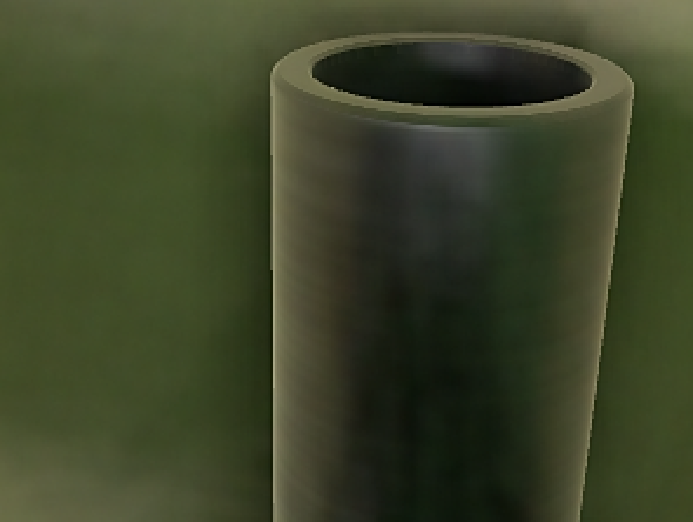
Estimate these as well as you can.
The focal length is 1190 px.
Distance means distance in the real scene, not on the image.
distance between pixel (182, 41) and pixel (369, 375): 4.2 cm.
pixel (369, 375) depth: 10.3 cm.
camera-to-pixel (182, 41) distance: 12.2 cm.
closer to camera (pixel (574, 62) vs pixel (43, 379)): Pixel (574, 62).
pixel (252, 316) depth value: 13.4 cm.
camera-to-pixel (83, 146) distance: 12.6 cm.
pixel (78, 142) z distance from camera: 12.6 cm.
